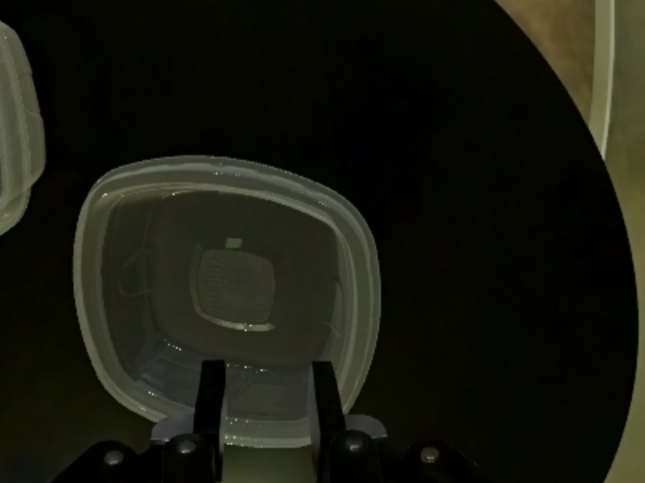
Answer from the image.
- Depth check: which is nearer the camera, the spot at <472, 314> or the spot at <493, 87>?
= spot at <493, 87>
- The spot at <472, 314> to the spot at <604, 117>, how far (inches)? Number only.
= 32.5
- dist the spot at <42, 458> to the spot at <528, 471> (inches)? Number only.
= 18.9
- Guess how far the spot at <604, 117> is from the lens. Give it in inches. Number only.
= 32.8
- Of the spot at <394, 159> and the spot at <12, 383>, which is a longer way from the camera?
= spot at <12, 383>
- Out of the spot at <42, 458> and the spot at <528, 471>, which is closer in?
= spot at <528, 471>
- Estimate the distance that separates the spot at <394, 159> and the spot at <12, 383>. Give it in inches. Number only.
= 15.8
